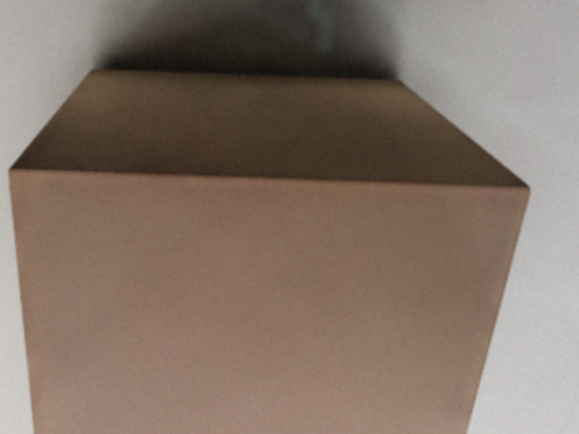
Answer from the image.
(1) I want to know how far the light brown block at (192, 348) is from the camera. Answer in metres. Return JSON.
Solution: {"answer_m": 0.085}
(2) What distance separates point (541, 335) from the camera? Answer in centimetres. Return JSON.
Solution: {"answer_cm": 16.2}
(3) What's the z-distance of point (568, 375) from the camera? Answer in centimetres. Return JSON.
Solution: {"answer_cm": 16.7}
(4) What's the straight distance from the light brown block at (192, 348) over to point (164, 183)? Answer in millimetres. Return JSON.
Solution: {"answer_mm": 22}
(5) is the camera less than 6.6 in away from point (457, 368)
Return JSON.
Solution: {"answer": true}
